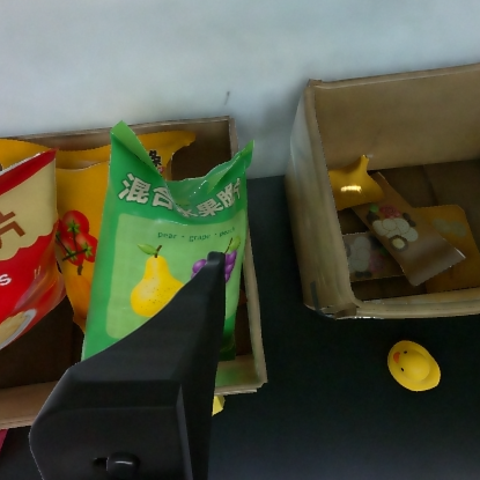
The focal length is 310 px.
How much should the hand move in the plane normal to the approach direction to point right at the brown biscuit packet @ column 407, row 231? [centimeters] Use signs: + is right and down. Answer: (13.2, 9.0)
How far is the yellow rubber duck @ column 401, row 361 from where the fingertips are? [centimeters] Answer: 25.7
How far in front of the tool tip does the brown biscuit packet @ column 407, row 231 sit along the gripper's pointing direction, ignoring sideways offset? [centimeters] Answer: 20.4
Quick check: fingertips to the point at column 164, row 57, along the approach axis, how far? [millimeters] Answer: 132
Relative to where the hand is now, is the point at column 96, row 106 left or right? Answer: left
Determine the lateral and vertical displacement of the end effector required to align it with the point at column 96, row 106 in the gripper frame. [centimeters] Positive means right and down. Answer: (-16.3, -4.5)
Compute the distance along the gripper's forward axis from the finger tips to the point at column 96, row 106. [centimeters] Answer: 15.9
